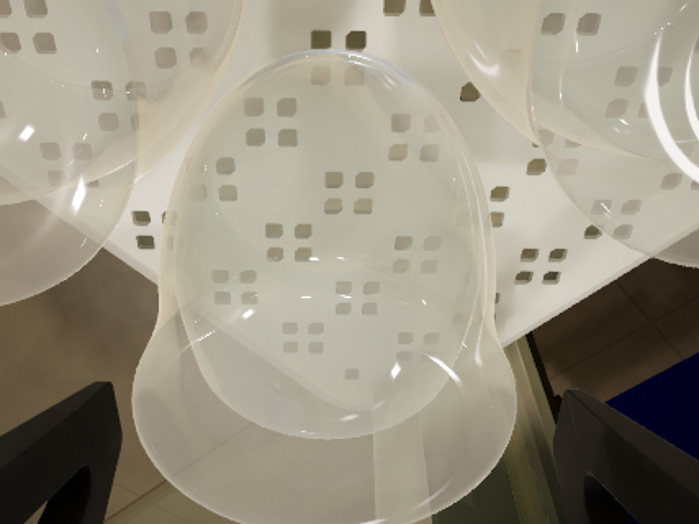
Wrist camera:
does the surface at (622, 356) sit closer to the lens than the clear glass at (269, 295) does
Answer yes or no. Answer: No
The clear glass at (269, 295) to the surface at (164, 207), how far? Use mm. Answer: 99 mm
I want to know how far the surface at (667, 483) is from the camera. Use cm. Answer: 8.1 cm
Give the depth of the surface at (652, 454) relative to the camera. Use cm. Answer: 8.7 cm
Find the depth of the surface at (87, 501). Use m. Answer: 0.103 m
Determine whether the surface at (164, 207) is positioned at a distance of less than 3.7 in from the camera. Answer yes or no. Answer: No
